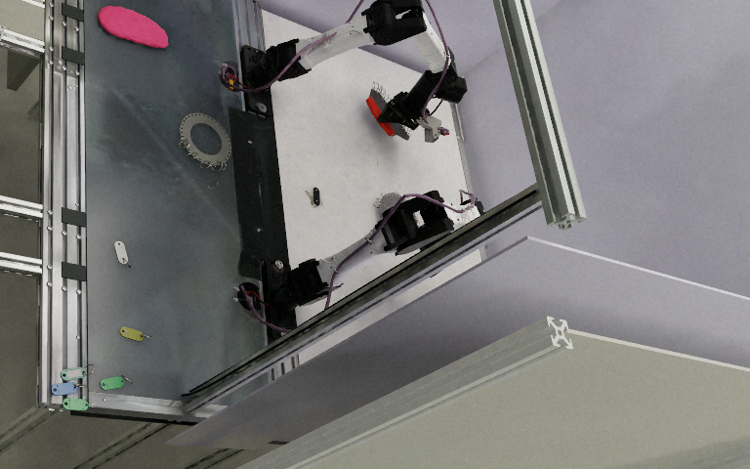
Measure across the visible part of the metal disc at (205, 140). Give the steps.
True span ≈ 13.9 cm
Opposite edges: (179, 126), (230, 154)
Apparent span = √((230 − 179)² + (154 − 126)²) = 58 px
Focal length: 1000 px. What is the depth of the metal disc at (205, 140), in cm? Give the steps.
Distance = focal length × true span / apparent span = 1000 × 13.9 / 58 = 239.7 cm
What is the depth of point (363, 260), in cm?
210.0
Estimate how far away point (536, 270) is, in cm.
147.0
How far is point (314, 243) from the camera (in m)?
2.435
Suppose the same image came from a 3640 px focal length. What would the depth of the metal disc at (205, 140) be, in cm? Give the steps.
Distance = focal length × true span / apparent span = 3640 × 13.9 / 58 = 872.3 cm
